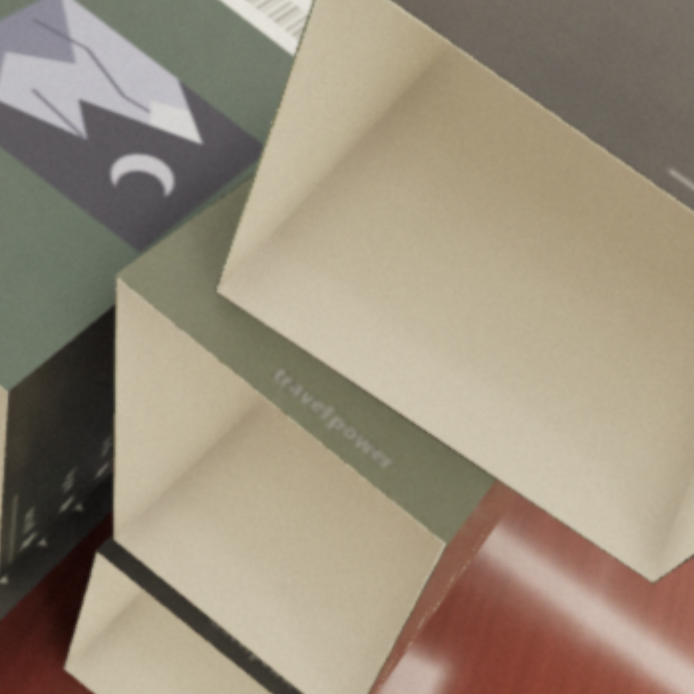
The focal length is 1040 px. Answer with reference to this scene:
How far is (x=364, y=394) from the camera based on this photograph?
197 millimetres

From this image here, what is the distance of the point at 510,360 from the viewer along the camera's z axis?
0.210 m

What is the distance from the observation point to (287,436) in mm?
301

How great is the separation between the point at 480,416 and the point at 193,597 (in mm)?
106

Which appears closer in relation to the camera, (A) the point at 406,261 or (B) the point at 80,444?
(A) the point at 406,261

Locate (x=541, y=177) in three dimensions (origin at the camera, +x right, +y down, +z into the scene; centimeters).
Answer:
(4.6, -4.0, 24.3)

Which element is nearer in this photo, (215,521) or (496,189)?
(496,189)

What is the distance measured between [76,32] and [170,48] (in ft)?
0.073

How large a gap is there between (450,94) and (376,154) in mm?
31

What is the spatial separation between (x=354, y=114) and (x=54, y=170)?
0.075 metres

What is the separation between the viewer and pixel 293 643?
26.9 cm

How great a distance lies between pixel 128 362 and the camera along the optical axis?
0.219m

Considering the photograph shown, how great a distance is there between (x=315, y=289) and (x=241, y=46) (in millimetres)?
106

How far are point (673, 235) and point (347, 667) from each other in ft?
0.452

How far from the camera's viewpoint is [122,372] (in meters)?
0.219

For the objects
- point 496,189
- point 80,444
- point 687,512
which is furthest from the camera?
point 80,444

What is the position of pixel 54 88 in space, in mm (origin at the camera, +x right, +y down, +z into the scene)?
(-67, -60, 257)

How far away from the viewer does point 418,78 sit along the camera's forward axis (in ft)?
0.815

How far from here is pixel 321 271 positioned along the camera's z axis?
20.8 cm

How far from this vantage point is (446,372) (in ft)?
0.669

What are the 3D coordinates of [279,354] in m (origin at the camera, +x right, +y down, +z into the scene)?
(-0.012, 0.002, 0.196)

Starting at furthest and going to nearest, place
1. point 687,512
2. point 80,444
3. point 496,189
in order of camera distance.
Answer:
point 80,444 > point 496,189 > point 687,512

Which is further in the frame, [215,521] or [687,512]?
[215,521]
